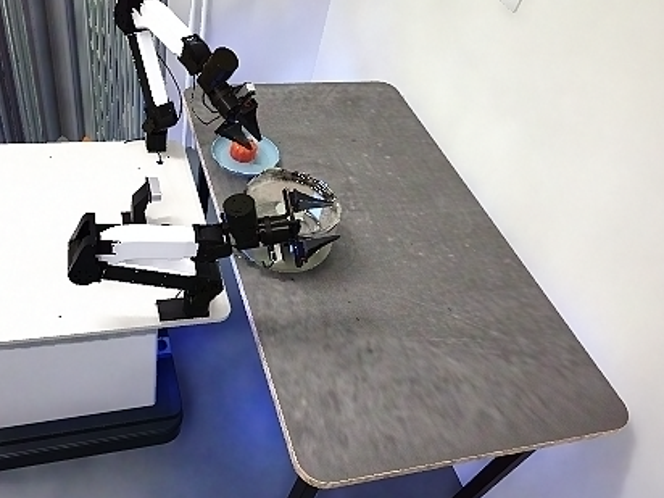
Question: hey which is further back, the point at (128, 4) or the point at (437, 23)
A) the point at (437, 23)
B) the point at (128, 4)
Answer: A) the point at (437, 23)

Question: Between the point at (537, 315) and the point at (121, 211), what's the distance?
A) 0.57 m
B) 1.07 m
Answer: B) 1.07 m

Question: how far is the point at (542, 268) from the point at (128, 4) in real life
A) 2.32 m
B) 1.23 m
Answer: B) 1.23 m

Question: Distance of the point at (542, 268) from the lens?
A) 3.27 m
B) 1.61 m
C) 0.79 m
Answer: B) 1.61 m

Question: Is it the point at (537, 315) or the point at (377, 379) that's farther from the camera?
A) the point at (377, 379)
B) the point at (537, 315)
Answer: B) the point at (537, 315)

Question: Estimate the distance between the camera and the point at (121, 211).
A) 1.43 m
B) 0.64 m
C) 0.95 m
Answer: A) 1.43 m

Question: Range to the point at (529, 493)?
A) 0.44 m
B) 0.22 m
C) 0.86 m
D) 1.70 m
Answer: D) 1.70 m

